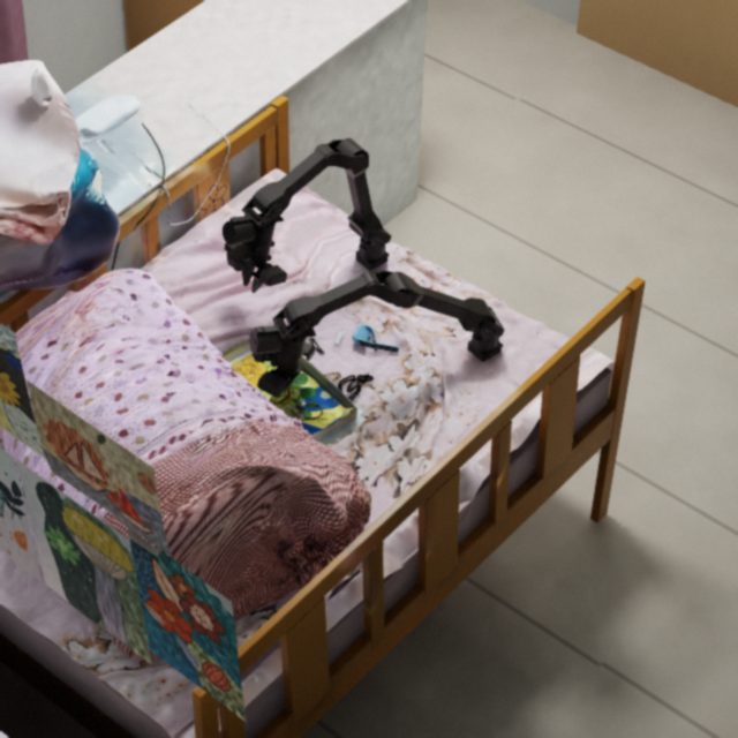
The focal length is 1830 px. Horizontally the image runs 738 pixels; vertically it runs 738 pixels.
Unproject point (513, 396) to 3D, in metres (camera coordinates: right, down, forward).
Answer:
(0.328, 0.061, 4.163)

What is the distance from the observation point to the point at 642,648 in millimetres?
4689

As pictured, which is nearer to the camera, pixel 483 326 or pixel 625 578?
pixel 483 326

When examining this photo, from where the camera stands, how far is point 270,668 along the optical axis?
3.897 m

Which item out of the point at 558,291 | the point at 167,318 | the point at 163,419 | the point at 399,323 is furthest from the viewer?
the point at 558,291

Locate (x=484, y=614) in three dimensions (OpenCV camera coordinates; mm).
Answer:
(301, 636, 4759)

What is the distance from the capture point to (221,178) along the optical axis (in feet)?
15.998

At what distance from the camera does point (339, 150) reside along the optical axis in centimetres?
453.2

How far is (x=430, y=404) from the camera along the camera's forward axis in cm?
447.1

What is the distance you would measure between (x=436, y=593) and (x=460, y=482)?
10.68 inches

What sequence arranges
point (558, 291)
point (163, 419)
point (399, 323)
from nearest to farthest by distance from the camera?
point (163, 419)
point (399, 323)
point (558, 291)

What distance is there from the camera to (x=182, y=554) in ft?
12.347

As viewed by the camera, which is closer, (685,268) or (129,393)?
(129,393)

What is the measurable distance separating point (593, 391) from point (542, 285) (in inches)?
45.42

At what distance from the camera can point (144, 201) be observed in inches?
183.66

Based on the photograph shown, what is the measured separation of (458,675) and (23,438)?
1.626m

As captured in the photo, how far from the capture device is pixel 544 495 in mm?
4571

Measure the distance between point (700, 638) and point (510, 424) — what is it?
3.072 feet

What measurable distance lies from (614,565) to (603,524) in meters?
0.146

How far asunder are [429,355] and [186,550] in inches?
41.87

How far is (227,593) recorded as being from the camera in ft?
12.753

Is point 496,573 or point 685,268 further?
point 685,268

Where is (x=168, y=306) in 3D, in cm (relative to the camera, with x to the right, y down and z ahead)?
(-47.6, -15.0, 436.8)
